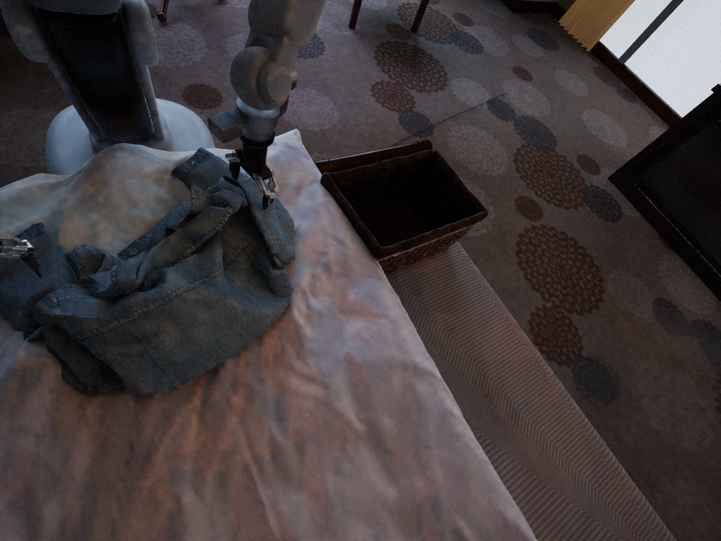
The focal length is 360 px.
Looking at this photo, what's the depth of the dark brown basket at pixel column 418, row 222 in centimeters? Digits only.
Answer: 128.6
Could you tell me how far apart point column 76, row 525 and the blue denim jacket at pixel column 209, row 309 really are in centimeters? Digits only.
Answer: 38.1
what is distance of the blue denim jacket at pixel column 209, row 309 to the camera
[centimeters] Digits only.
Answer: 66.2
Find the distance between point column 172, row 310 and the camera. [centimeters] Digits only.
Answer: 62.1
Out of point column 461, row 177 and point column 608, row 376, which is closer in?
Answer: point column 608, row 376
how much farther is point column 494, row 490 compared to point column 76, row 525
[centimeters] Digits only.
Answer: 18.9
